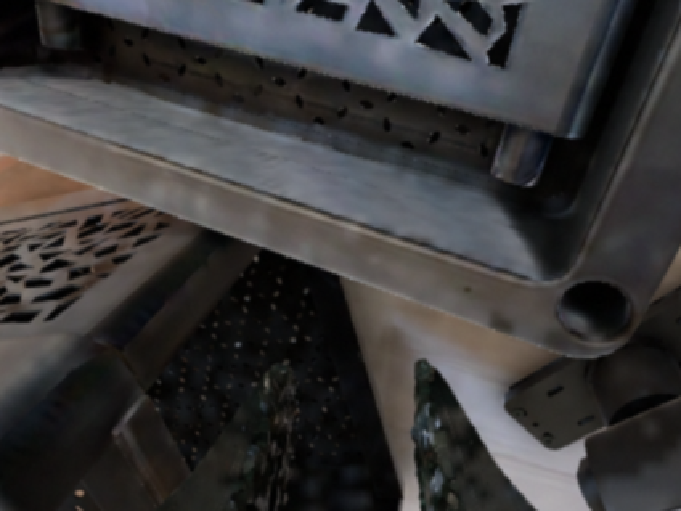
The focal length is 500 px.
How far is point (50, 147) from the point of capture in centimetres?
23.7

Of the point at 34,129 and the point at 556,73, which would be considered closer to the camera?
the point at 556,73

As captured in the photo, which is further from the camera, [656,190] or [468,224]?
[468,224]

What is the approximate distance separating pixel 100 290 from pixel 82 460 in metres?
0.071

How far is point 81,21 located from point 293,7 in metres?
0.145

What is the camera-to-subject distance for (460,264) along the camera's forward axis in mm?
173

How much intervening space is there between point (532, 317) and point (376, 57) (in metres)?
0.118

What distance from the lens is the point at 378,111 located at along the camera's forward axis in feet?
0.779

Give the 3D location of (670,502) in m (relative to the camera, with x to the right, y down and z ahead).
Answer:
(0.164, 0.122, 0.235)

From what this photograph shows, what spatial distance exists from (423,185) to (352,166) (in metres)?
0.035

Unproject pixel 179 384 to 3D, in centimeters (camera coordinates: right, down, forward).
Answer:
(-16.0, 12.9, 50.2)

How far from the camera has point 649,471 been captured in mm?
250

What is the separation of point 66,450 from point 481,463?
11.4 cm

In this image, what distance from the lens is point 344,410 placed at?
0.470 meters

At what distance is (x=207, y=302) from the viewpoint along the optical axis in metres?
0.205

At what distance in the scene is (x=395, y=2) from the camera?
0.625 feet

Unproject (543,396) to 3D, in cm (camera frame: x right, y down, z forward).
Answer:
(16.6, 11.5, 39.4)

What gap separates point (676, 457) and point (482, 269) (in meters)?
0.176

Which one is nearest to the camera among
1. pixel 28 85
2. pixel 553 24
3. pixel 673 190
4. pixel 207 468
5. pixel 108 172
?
pixel 207 468

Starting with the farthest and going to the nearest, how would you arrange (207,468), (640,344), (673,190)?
(640,344), (673,190), (207,468)

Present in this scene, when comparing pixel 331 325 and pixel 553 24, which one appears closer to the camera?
pixel 553 24

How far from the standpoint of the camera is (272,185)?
203 millimetres

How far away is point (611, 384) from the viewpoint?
33.5 centimetres
